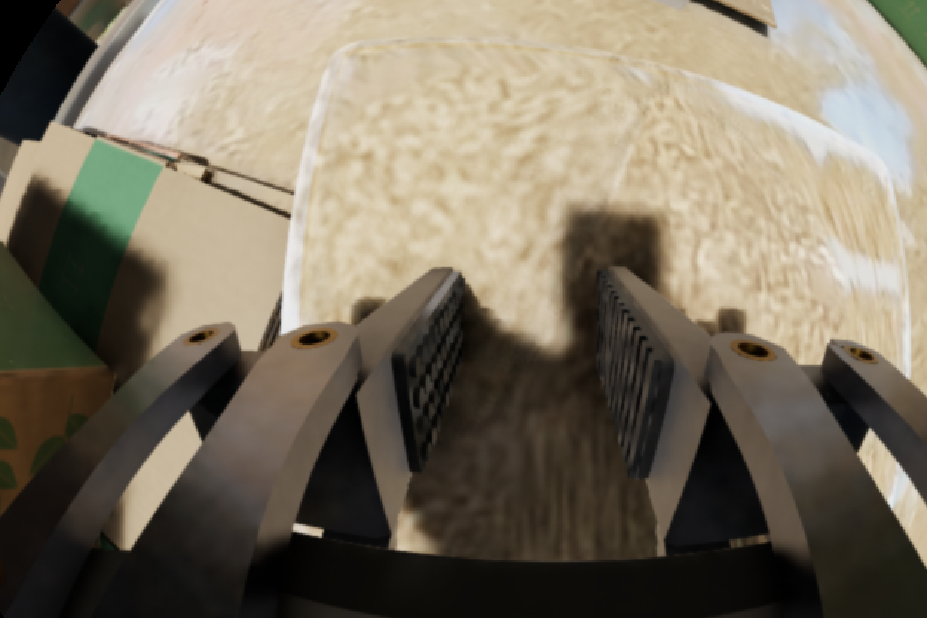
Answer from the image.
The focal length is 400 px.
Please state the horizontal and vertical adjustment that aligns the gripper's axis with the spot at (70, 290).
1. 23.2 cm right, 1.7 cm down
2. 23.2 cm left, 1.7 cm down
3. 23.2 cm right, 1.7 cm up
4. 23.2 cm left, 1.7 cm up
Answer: 4. 23.2 cm left, 1.7 cm up
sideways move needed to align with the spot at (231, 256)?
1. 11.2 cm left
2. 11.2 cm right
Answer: 1. 11.2 cm left
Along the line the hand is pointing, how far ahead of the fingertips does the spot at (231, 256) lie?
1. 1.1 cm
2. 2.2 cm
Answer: 2. 2.2 cm
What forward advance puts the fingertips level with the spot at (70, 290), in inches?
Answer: 0.2 in.
